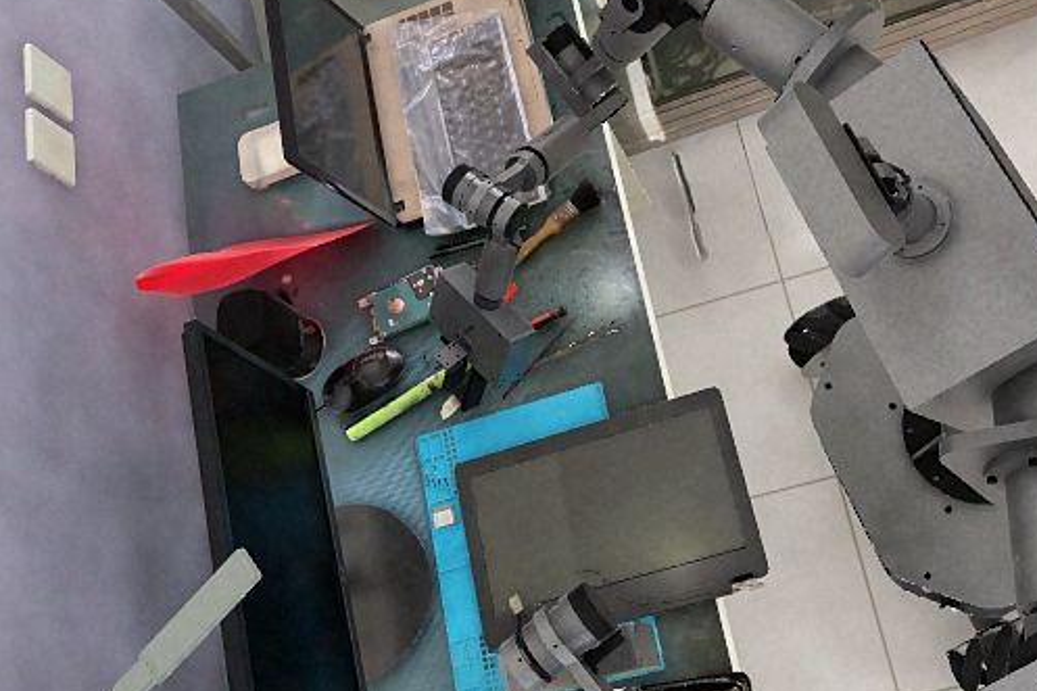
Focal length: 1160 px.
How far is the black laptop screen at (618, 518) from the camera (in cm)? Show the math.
True size: about 32.5 cm
Opposite edges: (484, 558), (729, 485)
Size in pixels = sqrt((729 - 484)^2 + (558 - 485)^2) = 256 px
Distance = focal length * true size / size in pixels = 1160 * 32.5 / 256 = 147.3 cm
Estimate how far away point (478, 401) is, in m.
1.539
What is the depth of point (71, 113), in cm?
155.7
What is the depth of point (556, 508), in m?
1.468
